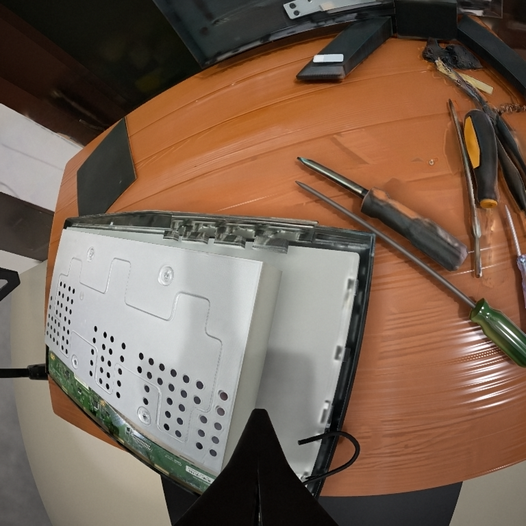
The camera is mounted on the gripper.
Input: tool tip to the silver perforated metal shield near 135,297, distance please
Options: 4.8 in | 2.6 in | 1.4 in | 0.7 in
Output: 4.8 in
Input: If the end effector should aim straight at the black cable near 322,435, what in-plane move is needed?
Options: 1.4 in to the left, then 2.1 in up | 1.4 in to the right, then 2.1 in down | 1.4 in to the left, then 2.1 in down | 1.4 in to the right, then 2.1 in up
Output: 1.4 in to the right, then 2.1 in down
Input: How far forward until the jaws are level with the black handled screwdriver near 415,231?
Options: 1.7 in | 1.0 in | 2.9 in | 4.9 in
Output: 2.9 in
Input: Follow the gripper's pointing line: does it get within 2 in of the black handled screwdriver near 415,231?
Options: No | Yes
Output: No
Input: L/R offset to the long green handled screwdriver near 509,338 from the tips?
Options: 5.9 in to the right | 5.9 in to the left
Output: 5.9 in to the right
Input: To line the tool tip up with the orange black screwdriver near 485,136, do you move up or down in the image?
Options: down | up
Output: up
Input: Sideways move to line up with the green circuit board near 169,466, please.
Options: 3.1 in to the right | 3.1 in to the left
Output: 3.1 in to the left
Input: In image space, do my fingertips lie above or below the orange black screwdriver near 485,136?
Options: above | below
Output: below
